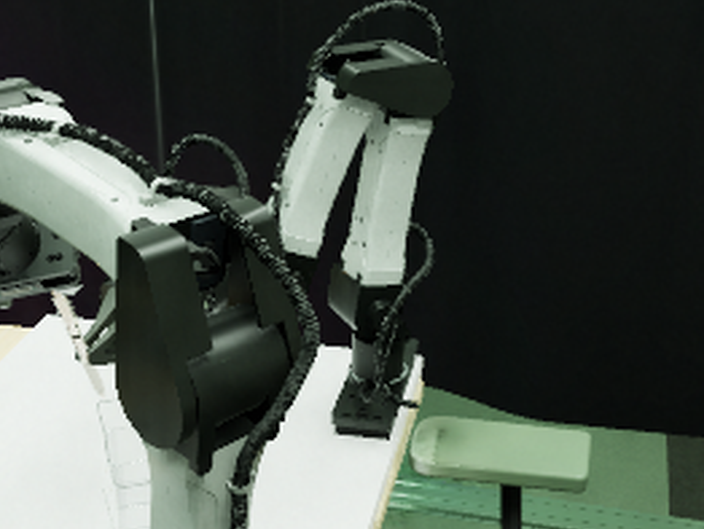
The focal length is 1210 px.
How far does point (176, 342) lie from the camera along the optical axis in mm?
687

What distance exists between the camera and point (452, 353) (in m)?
2.637

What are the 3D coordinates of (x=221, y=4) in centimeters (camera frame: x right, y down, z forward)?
(-22.3, -45.4, 214.9)

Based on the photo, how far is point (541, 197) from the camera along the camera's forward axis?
2.383 metres

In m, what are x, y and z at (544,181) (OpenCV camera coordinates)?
(0.379, -0.164, 2.367)

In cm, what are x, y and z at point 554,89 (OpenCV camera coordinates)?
(38.7, -33.5, 228.6)

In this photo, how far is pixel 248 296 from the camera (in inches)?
29.69

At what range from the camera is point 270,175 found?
2.331 meters

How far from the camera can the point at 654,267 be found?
2358 millimetres

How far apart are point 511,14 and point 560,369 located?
0.750 metres

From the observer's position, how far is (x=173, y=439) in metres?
0.705

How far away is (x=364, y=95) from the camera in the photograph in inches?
48.70

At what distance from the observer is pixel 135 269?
68.2 centimetres
